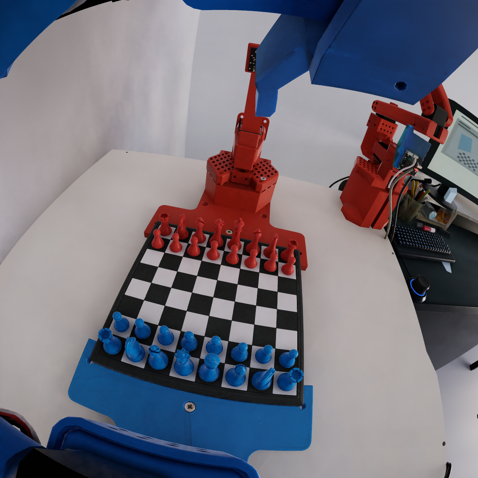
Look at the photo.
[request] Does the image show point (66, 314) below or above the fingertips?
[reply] below
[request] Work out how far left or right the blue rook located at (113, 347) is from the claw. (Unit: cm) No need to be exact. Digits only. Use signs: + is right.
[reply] -9
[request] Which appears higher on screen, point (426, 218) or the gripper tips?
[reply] the gripper tips
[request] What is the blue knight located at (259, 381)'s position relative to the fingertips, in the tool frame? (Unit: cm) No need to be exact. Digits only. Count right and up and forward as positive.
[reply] [3, -14, 11]
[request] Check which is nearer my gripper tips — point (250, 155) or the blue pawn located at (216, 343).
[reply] blue pawn located at (216, 343)
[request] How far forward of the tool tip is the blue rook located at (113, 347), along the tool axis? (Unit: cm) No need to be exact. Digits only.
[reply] 12
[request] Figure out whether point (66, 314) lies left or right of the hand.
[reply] left
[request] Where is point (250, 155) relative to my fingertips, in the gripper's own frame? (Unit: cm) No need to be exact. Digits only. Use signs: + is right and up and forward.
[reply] [4, 9, 23]
